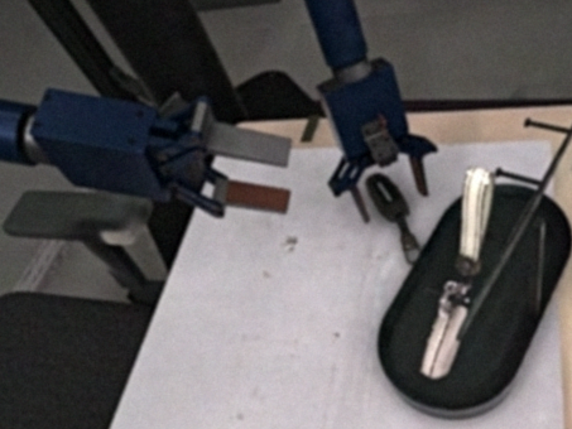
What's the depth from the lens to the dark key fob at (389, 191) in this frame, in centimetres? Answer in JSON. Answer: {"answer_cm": 67.5}
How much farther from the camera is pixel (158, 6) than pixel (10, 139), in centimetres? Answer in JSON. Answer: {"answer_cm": 48.2}
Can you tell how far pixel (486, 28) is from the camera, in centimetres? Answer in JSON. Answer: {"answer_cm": 182.1}
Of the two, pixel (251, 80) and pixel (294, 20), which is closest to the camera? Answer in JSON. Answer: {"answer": "pixel (251, 80)"}
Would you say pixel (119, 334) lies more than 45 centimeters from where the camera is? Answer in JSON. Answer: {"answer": true}
